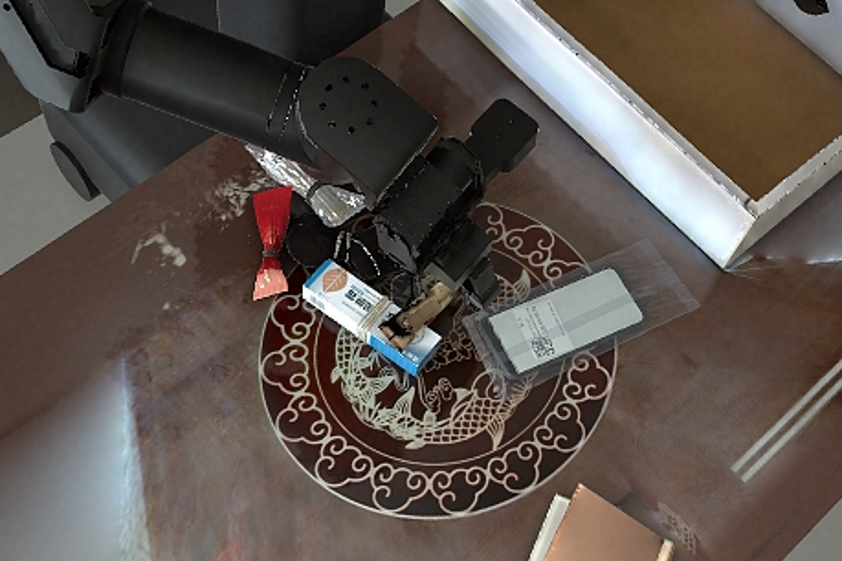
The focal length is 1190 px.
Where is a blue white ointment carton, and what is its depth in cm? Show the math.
Location: (373, 307)
Edges: (356, 337), (385, 297)
Apparent size = sqrt((385 - 356)^2 + (337 - 297)^2) = 49 px
Physical size ≈ 5.1 cm
Depth = focal length * physical size / apparent size = 1190 * 5.1 / 49 = 123.9 cm
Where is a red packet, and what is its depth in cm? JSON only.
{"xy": [268, 283], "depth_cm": 122.6}
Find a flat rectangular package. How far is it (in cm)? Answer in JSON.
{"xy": [556, 338], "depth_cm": 123.9}
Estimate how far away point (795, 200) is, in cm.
130.5
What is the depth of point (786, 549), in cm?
118.0
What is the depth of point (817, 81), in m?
1.436
